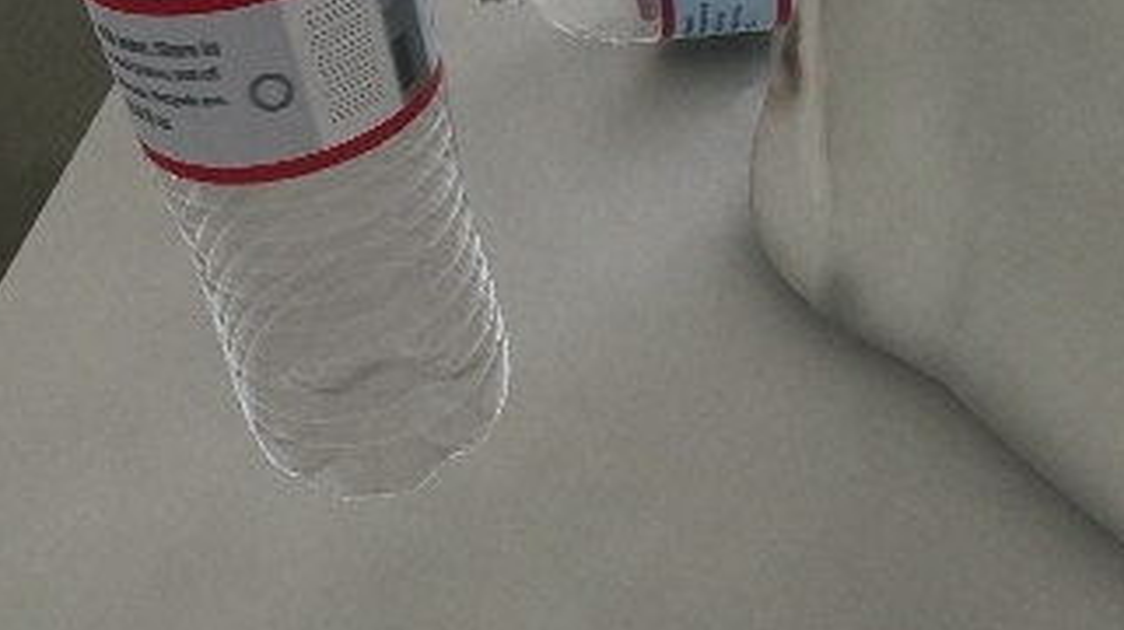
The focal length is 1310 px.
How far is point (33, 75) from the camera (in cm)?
100.9
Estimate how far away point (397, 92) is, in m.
0.250
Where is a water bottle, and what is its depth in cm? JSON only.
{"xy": [267, 54], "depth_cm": 23.1}
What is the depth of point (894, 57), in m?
0.286
